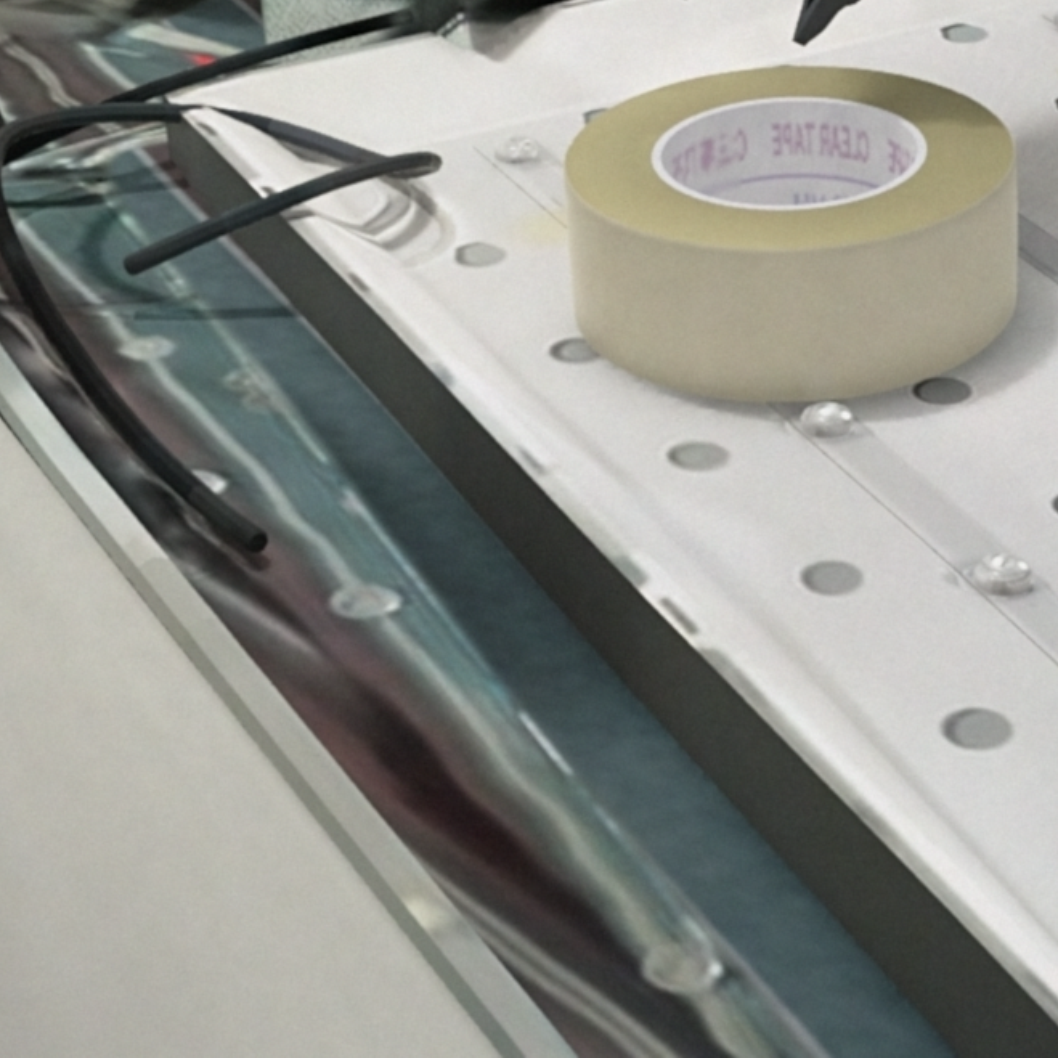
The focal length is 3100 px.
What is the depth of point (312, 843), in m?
0.662
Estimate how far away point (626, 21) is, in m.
1.112
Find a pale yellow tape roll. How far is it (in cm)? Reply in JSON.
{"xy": [715, 201], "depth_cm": 88.3}
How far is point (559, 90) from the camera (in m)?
1.082
